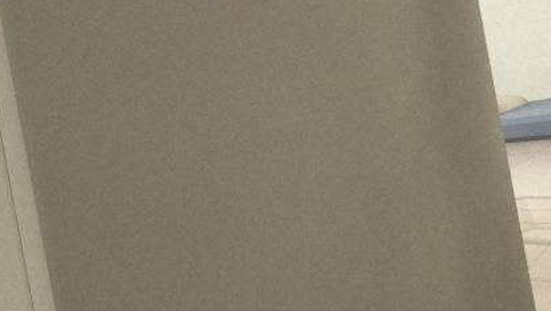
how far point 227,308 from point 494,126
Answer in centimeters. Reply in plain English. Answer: roughly 32 cm
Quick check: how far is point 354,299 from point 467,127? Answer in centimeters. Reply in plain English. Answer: Roughly 19 cm in a straight line.
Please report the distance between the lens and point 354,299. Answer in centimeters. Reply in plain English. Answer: It's roughly 31 cm from the lens.
